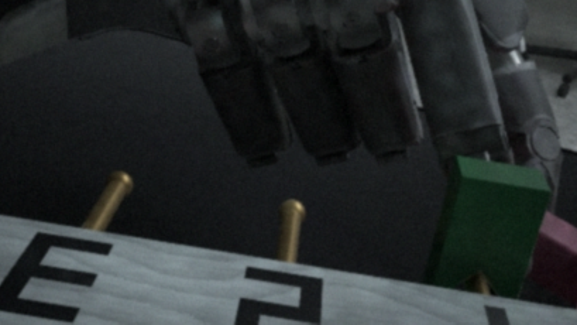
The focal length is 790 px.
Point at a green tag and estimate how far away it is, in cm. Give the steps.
Position in the image: (494, 208)
Endpoints: (477, 272), (506, 163)
Size in the image = sqrt((506 - 477)^2 + (272 - 163)^2) = 113 px
True size ≈ 2.3 cm
Distance from the camera = focal length * true size / size in the image = 790 * 2.3 / 113 = 16.1 cm
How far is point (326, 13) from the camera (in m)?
0.20
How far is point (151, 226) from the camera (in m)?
0.31
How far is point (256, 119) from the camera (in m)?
0.24
